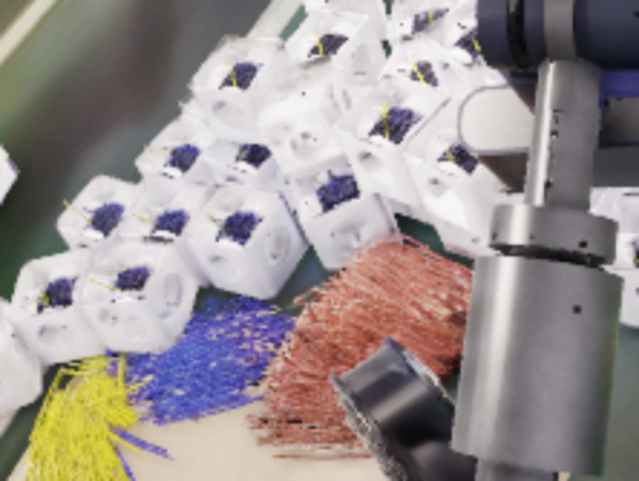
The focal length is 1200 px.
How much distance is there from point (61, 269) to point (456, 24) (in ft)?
1.49

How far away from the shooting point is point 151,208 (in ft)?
3.95

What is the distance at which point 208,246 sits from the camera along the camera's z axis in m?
1.11

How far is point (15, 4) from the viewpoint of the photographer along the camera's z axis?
1.75 meters

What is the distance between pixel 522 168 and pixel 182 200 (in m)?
0.48

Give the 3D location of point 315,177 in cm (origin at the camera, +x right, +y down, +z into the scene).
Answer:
(-0.4, -6.1, 114.8)

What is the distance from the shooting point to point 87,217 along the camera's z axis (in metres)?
1.23

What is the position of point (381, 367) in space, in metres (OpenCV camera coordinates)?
(0.042, 0.087, 0.847)

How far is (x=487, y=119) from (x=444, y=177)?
0.18m

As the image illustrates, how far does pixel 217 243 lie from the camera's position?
3.721ft

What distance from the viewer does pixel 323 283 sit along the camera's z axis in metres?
1.09

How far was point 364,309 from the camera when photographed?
1033 millimetres

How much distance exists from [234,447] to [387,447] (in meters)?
0.27

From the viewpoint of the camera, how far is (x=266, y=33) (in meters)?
1.45

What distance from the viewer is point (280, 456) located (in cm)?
101.0

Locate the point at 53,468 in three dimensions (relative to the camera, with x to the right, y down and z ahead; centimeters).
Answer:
(-24.1, 20.5, 108.6)

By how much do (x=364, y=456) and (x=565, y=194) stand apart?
1.466 ft
